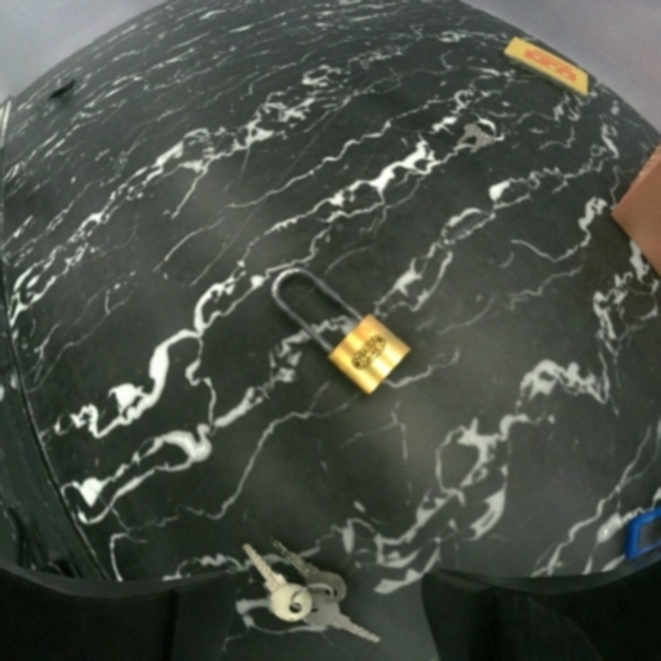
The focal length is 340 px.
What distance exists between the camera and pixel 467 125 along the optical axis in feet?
0.692

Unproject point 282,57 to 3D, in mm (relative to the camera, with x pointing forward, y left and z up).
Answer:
(254, 48, 269)

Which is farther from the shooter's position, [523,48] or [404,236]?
[523,48]

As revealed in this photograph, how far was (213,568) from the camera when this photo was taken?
0.430ft

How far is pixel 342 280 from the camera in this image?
6.88 inches

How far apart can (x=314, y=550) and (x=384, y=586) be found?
3.9cm

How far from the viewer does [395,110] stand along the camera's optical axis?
0.720ft

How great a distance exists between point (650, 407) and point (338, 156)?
26.5 cm

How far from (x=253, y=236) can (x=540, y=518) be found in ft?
0.725

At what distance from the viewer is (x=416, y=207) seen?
7.43 inches

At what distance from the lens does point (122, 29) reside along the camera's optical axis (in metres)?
0.358

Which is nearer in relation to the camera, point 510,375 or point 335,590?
point 335,590

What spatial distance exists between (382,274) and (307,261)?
0.133 feet

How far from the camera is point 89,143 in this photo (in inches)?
9.14

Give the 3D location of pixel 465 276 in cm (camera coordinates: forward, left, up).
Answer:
(17.4, -7.4, 2.9)

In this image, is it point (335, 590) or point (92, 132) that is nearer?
point (335, 590)

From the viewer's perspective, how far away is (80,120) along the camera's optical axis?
0.822ft
